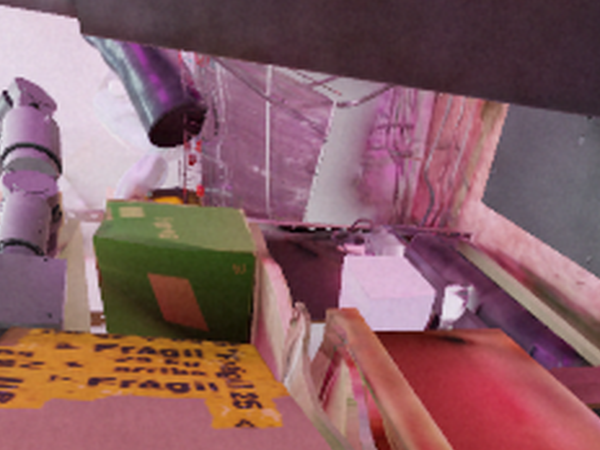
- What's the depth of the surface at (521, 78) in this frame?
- About 18.3 inches from the camera.
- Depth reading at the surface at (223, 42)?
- I'd say 16.2 inches.
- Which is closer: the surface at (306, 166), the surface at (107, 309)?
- The surface at (107, 309) is nearer the lens.
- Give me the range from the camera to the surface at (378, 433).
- Roughly 13.1 inches.
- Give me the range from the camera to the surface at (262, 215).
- Estimated at 63.5 inches.
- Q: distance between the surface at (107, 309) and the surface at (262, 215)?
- I'd say 22.8 inches.
